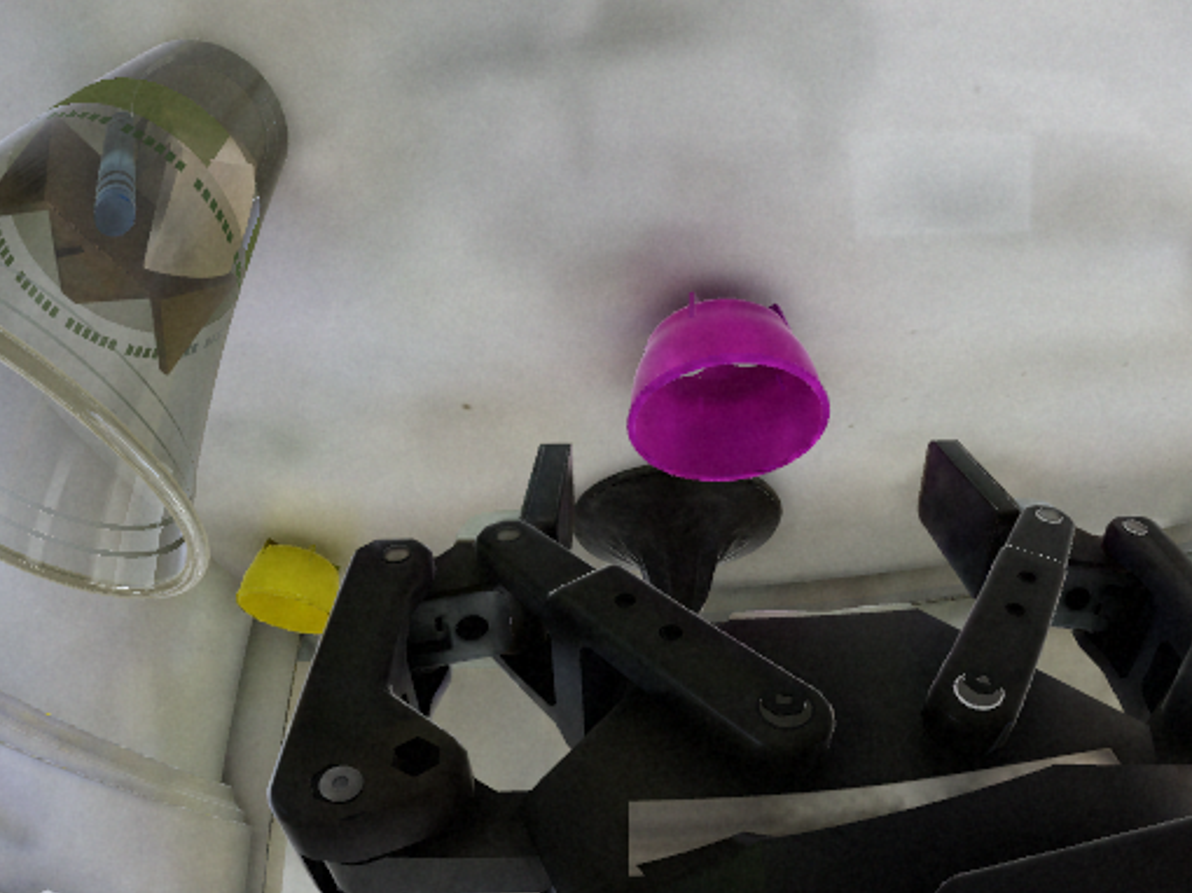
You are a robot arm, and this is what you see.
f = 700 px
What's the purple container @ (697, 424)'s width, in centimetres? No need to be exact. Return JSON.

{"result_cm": 6}

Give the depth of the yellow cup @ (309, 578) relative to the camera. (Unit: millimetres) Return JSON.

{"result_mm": 326}

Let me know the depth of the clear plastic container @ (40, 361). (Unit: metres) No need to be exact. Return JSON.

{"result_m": 0.07}

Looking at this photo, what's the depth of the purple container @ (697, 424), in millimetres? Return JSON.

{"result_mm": 232}

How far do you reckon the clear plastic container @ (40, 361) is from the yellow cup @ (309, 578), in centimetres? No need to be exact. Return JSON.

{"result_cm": 29}

